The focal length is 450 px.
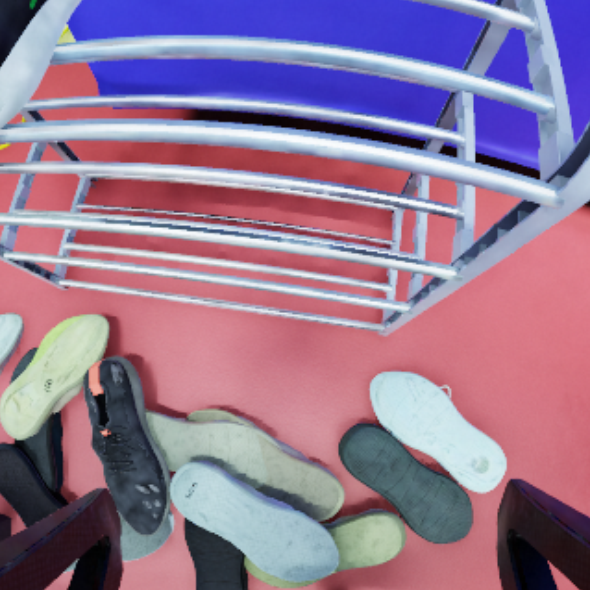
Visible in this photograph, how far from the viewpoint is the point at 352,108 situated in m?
0.619

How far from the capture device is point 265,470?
0.625 metres

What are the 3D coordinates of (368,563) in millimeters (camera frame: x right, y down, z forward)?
(112, 396, 571)

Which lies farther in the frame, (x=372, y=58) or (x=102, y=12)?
(x=102, y=12)

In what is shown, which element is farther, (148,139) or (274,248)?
(274,248)

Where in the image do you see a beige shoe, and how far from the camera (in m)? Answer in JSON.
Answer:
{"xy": [241, 455], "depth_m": 0.621}

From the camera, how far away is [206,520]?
550 mm

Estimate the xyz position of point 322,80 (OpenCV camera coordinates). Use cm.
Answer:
(3.8, -29.9, 57.2)

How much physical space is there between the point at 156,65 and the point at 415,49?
1.132 feet

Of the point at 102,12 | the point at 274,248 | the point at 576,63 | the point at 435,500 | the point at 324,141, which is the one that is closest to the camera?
the point at 324,141

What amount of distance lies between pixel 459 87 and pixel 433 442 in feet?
1.785

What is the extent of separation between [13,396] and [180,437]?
28.9 centimetres

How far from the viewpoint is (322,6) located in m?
0.438

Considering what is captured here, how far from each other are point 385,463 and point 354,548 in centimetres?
13.8

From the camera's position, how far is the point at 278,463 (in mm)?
625

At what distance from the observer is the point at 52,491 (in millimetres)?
616

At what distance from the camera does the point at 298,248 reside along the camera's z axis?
14.08 inches

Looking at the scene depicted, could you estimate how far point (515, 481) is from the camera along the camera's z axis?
0.088 m

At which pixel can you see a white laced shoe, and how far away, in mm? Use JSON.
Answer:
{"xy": [428, 405], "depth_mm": 643}
